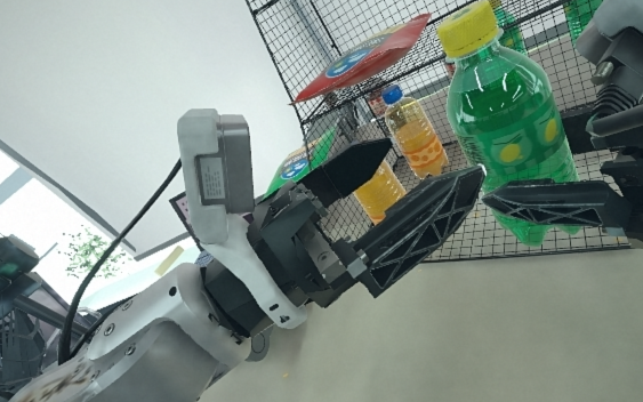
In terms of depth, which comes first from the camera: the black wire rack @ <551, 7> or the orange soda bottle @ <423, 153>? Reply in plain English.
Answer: The black wire rack is closer to the camera.
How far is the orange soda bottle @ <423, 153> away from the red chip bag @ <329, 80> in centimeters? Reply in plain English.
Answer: Approximately 20.7 centimeters.
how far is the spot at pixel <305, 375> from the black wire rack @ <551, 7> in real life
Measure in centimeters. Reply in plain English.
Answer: approx 45.6 centimeters
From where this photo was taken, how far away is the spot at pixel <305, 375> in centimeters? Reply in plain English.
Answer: Somewhere near 41.9 centimeters.
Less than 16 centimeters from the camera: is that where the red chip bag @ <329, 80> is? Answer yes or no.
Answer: no
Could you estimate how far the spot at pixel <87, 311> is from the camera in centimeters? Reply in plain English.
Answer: Around 159.8 centimeters.
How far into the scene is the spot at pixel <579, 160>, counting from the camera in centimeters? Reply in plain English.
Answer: Looks like 40.4 centimeters.
